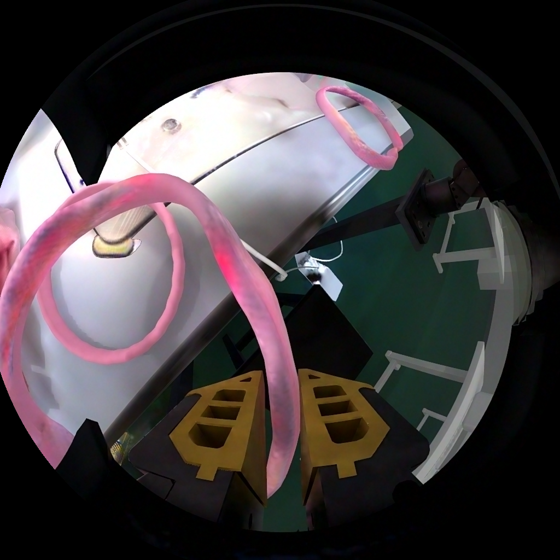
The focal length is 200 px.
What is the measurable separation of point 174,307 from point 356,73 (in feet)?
0.522

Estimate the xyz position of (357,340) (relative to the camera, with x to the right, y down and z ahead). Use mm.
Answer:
(255, 201, 616)

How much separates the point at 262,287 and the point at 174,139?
0.195m

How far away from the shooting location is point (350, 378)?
23.83 inches

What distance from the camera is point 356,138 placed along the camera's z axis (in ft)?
0.742

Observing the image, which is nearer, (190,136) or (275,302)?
(275,302)

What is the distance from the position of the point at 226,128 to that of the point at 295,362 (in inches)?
21.27

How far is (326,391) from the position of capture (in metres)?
0.068

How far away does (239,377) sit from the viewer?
78mm

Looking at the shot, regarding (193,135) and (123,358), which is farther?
(193,135)

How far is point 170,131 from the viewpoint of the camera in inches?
6.00

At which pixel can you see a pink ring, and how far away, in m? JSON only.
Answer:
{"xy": [332, 114], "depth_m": 0.218}

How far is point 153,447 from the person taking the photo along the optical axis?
29mm

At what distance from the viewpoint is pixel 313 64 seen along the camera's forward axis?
0.009 meters

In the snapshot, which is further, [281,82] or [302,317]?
[302,317]

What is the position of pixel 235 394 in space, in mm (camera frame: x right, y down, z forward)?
(-17, 43, 67)

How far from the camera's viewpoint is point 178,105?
0.502 ft

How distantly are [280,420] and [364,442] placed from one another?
0.135 ft

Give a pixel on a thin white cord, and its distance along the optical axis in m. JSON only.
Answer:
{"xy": [278, 268], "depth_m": 0.186}
